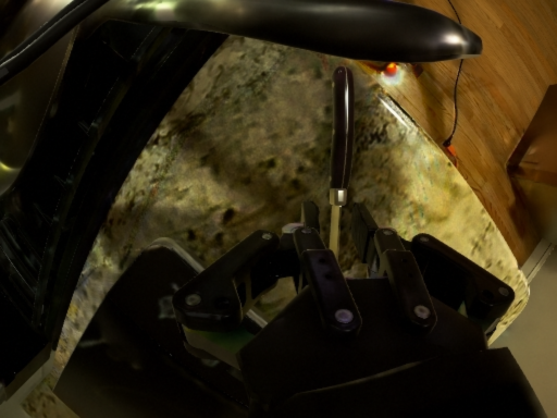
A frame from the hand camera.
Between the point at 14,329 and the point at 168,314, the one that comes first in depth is the point at 168,314.
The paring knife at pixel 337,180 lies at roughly 17.3 cm from the camera.
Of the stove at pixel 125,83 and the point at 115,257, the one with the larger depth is the point at 115,257.
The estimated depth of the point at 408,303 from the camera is 7.3 cm.
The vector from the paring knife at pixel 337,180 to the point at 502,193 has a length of 146.8 cm.
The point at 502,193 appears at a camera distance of 107.3 cm.
